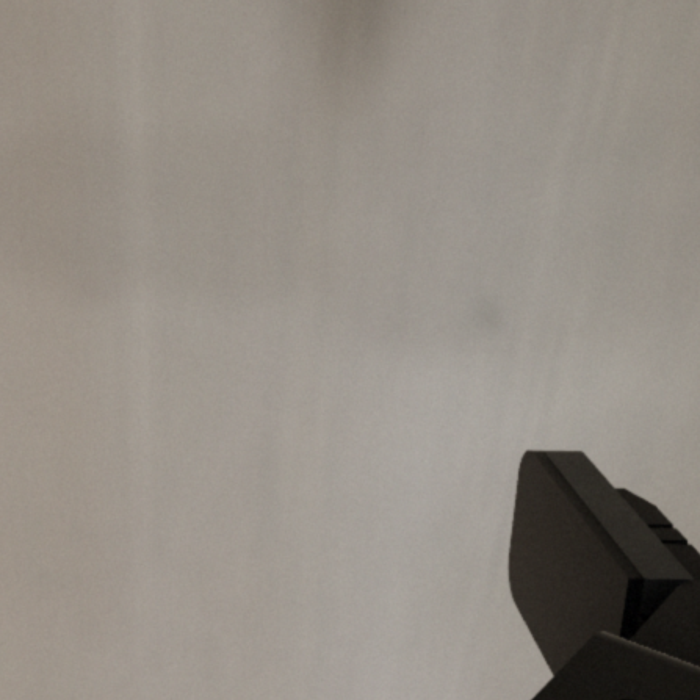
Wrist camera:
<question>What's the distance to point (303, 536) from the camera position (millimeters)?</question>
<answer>Somewhere near 264mm.</answer>
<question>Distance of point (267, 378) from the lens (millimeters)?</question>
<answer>It's roughly 240mm from the lens.</answer>
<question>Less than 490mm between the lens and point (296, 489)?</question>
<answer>Yes</answer>
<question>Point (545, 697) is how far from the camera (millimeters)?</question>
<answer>Roughly 83mm from the viewpoint.</answer>
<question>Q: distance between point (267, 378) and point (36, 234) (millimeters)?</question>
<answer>Roughly 59mm in a straight line.</answer>
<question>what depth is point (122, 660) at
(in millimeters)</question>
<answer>Somewhere near 285mm.</answer>
